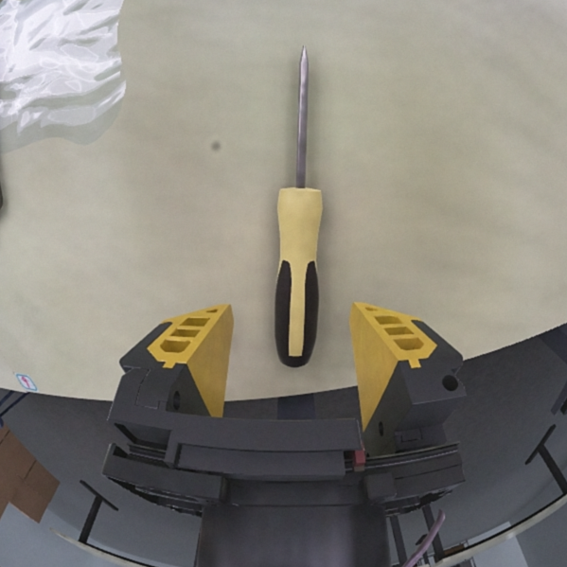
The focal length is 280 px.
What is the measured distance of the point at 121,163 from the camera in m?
0.143

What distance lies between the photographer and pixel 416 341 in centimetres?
10.0

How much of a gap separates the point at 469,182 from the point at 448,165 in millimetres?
20

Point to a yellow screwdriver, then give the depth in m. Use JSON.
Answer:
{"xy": [292, 282], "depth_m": 0.148}

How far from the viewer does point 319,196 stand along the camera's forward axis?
0.135 meters

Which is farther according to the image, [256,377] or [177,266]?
[256,377]

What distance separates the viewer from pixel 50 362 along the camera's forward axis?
215mm

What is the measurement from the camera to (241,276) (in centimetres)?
17.3

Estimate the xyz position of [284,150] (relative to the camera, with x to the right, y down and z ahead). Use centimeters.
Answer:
(0.0, -7.2, 14.2)

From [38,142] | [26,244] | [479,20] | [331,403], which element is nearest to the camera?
[479,20]

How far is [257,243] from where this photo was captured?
0.164 metres

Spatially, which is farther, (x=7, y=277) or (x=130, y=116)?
(x=7, y=277)

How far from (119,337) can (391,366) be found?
0.649 feet

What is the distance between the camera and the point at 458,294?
0.176 meters

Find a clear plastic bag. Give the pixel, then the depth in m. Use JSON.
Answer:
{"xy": [64, 76], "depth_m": 0.109}

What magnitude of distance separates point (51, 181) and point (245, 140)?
0.478 ft

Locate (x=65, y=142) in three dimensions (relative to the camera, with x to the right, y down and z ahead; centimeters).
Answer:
(-14.9, -9.4, 13.5)

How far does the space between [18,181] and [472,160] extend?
329mm

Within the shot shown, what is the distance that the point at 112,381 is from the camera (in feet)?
0.714
